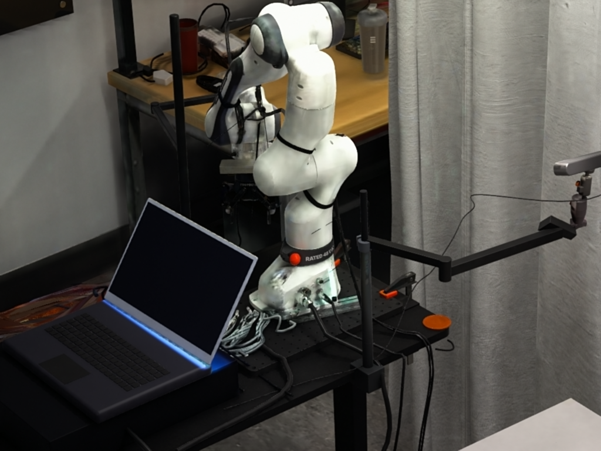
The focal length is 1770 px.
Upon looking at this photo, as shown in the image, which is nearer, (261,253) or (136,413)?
(136,413)

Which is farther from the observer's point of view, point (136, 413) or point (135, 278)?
point (135, 278)

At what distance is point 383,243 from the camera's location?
3825mm

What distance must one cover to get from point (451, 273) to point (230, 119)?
0.749 metres

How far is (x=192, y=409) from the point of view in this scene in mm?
3860

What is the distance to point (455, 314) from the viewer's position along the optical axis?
15.951 feet

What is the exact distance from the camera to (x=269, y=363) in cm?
401.8

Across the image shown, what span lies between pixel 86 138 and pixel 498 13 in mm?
2123

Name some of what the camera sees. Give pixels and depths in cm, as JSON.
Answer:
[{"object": "black cable", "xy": [386, 443], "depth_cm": 404.7}, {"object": "laptop", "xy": [175, 274], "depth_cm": 395.3}, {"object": "shaker bottle", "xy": [371, 36], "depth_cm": 568.6}, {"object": "coiled grey cable", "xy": [238, 336], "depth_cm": 408.1}]

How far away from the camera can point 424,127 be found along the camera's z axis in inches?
181.98

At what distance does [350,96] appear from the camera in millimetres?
5598

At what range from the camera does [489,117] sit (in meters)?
4.350

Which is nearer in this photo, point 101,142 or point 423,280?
point 423,280

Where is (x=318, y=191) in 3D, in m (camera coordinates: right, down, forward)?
(0.043, -0.079, 4.102)

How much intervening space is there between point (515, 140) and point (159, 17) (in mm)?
1958

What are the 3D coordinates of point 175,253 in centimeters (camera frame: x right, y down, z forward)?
(-28.0, 6.2, 397.1)

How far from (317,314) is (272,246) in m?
0.506

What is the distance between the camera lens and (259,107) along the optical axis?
4234 millimetres
